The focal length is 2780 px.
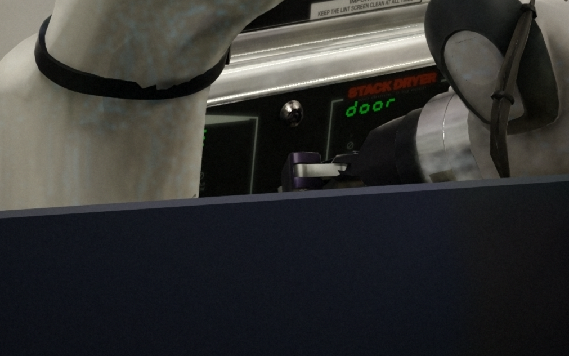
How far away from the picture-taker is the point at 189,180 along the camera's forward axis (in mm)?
1402

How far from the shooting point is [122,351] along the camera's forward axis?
1.04m

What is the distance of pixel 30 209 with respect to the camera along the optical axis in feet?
3.39

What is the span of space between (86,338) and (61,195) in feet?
1.12

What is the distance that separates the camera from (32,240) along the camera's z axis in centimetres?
102.9

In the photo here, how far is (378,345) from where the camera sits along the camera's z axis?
1.07 m

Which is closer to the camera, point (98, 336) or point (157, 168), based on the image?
point (98, 336)

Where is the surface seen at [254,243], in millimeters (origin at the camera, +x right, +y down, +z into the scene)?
(-12, 25, 1056)

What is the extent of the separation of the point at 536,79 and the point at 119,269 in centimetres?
78.6

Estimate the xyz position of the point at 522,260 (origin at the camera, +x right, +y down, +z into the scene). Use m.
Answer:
(0.093, 0.032, 1.090)

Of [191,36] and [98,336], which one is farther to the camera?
[191,36]

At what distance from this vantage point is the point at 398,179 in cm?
191.3

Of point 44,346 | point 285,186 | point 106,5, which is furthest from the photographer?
point 285,186

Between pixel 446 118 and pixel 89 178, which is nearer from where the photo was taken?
pixel 89 178

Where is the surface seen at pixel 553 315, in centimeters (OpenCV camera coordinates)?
(10.6, 5.4, 109.4)

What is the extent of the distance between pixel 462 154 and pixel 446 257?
78.9 cm

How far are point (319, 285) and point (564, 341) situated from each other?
0.10 m

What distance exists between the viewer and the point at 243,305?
1.05 meters

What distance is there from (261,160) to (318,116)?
5.6cm

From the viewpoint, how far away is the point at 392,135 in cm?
192.3

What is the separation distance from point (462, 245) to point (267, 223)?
8.0cm

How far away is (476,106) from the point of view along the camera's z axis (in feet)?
5.95

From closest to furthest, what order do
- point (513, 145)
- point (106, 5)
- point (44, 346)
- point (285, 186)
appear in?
point (44, 346), point (106, 5), point (513, 145), point (285, 186)
